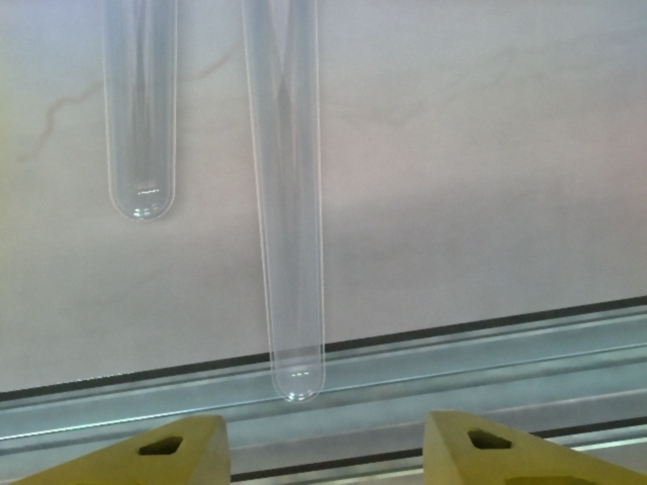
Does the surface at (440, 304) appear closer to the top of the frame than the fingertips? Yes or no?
yes
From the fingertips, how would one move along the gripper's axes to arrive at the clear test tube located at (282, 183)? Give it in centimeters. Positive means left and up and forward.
[1, 2, 4]
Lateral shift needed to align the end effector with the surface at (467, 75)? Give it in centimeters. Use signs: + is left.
-3
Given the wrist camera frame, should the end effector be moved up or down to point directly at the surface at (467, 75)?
up
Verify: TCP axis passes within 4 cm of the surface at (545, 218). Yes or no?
no
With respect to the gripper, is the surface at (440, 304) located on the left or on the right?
right
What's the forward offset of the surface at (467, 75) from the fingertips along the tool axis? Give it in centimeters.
6
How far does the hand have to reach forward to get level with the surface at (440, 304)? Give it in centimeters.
5
